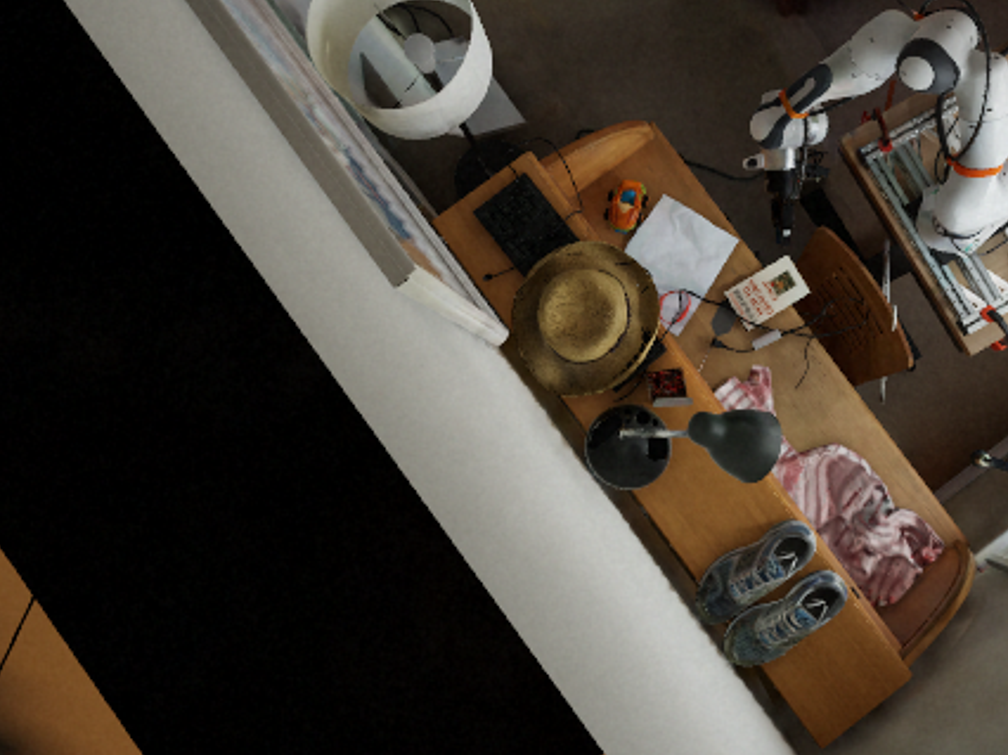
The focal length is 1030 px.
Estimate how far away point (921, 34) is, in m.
1.93
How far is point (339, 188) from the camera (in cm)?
110.0
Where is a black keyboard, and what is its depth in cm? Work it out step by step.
Location: (514, 247)
Edge pixels: (498, 191), (548, 255)
Apparent size = √((548 - 498)² + (255 - 191)²) = 81 px
True size ≈ 15.9 cm
Depth = focal length · true size / apparent size = 1030 · 15.9 / 81 = 202.2 cm
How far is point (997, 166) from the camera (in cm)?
201.1
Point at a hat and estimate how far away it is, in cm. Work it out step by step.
Location: (561, 334)
Edge pixels: (530, 372), (638, 264)
Apparent size = √((638 - 530)² + (372 - 264)²) = 153 px
True size ≈ 29.9 cm
Depth = focal length · true size / apparent size = 1030 · 29.9 / 153 = 201.3 cm
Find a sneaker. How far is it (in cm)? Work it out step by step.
Location: (767, 628)
Edge pixels: (724, 654), (846, 586)
Apparent size = √((846 - 724)² + (654 - 586)²) = 140 px
True size ≈ 26.0 cm
Depth = focal length · true size / apparent size = 1030 · 26.0 / 140 = 191.3 cm
